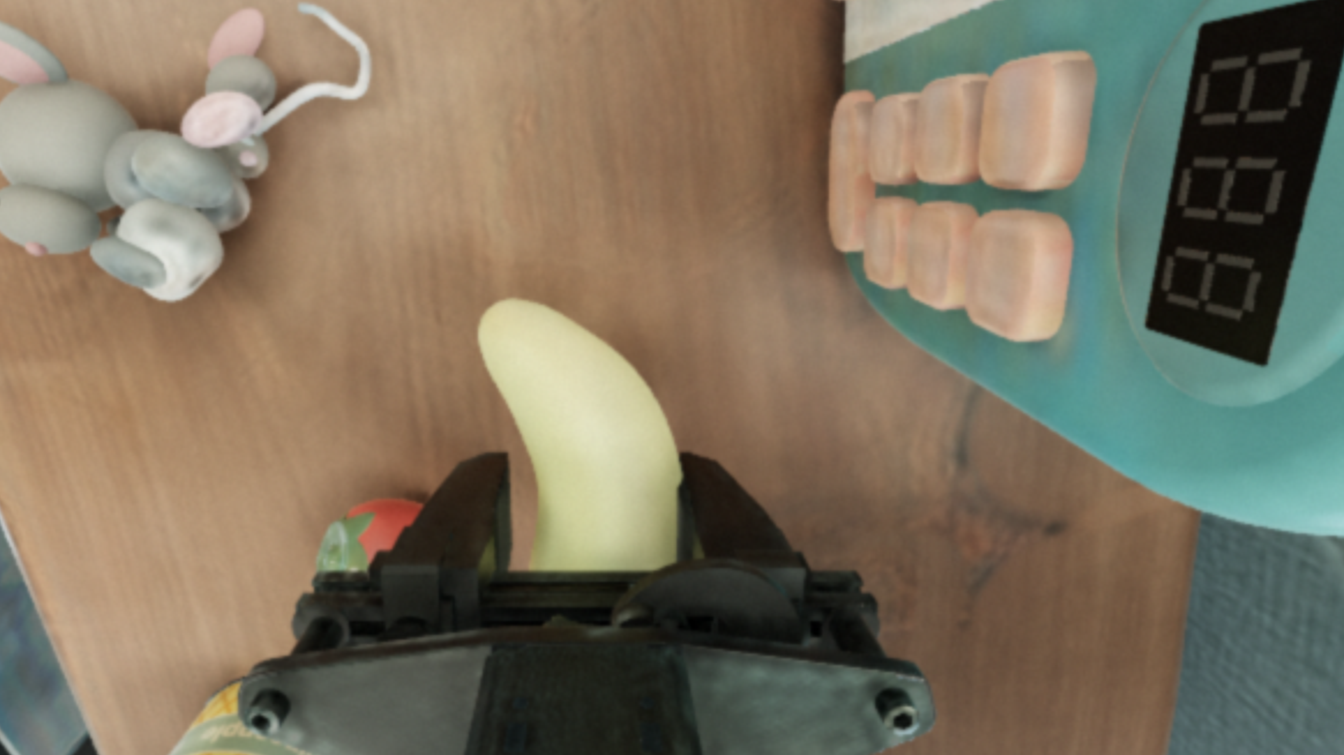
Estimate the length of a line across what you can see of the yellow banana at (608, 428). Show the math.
True size ≈ 2.9 cm
Opposite edges: (527, 446), (664, 416)
Size in the image = √((664 − 527)² + (446 − 416)²) = 140 px
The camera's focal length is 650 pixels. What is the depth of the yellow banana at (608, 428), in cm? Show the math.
Depth = focal length × true size / size in the image = 650 × 2.9 / 140 = 13.5 cm
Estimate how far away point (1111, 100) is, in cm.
7.8
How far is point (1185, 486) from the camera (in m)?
0.072
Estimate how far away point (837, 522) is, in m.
0.210
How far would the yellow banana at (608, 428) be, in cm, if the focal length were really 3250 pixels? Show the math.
Depth = focal length × true size / size in the image = 3250 × 2.9 / 140 = 67.3 cm
